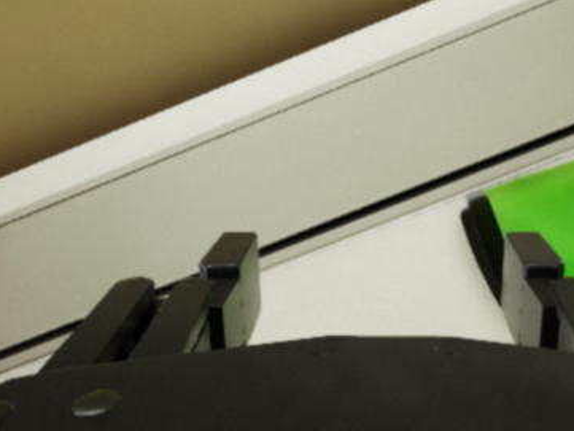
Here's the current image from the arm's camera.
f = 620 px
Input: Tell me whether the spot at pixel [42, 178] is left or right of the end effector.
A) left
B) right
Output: A
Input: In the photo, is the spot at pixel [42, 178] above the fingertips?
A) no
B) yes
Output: B
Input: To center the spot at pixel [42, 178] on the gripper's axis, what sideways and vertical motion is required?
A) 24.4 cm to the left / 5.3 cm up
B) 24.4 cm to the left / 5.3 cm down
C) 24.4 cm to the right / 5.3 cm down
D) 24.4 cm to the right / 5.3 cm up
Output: B
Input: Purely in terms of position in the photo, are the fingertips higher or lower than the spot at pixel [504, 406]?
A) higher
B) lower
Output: A
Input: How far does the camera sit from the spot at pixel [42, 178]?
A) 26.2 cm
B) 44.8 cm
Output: B
